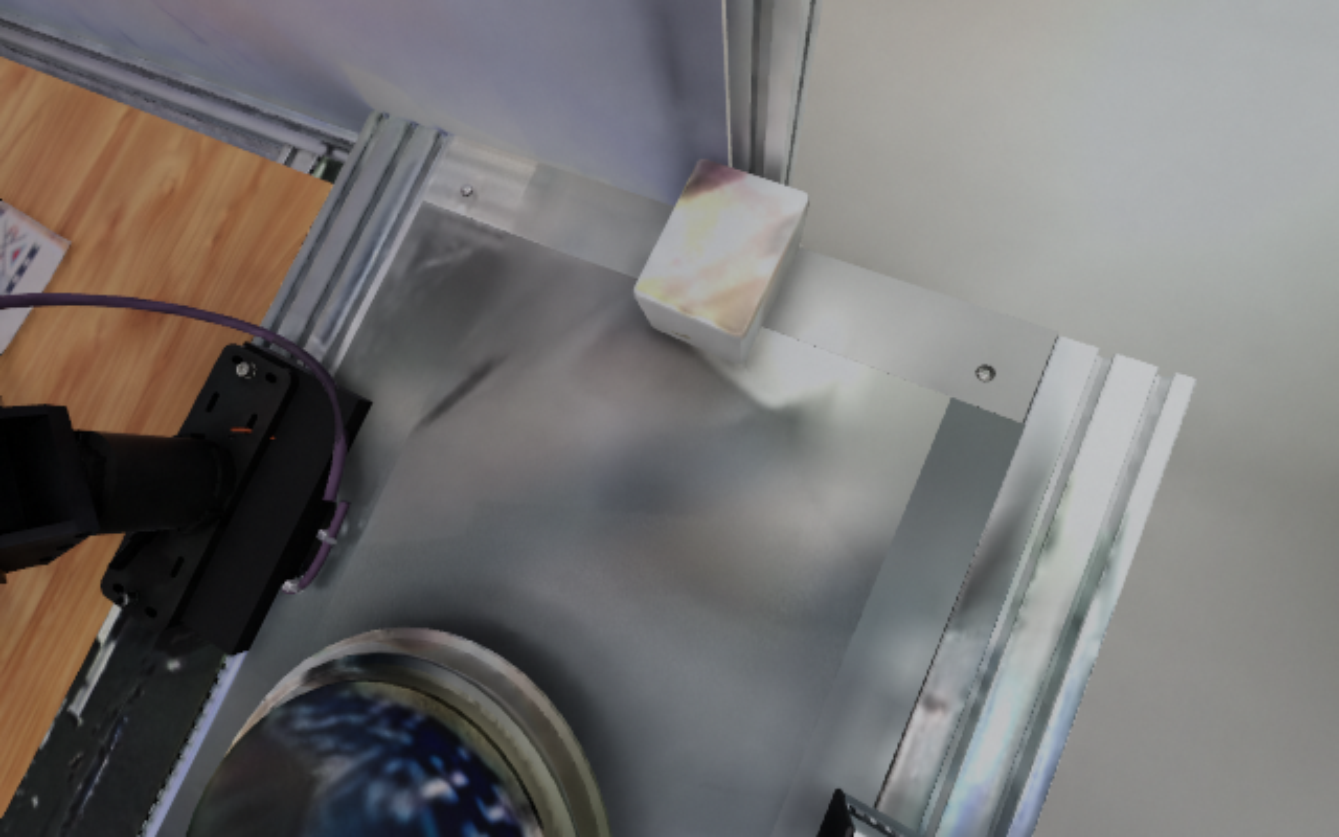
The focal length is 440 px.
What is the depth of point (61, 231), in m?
0.407
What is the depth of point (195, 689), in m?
0.312
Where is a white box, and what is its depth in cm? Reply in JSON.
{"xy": [714, 291], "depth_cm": 23.0}
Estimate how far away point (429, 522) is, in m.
0.301
